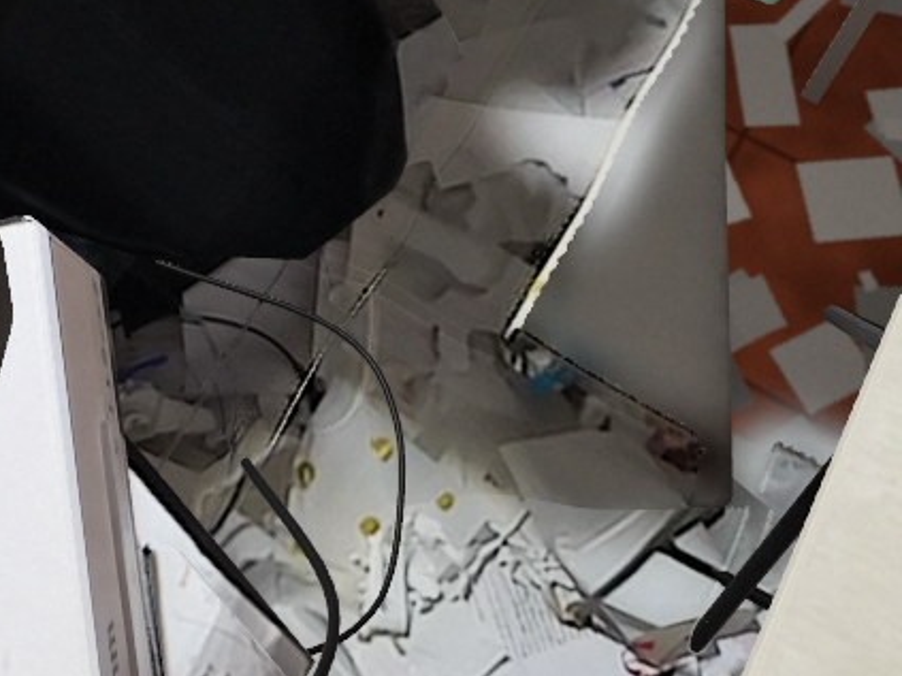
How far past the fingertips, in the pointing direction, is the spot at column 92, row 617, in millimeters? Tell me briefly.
Estimated 201mm.
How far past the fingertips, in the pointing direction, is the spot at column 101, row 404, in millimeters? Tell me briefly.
Estimated 278mm.
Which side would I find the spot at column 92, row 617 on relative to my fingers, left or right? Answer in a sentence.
That's left.
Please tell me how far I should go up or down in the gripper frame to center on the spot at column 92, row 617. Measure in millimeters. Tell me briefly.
Roughly 248mm down.
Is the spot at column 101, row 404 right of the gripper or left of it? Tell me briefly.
Left, as far as I can tell.
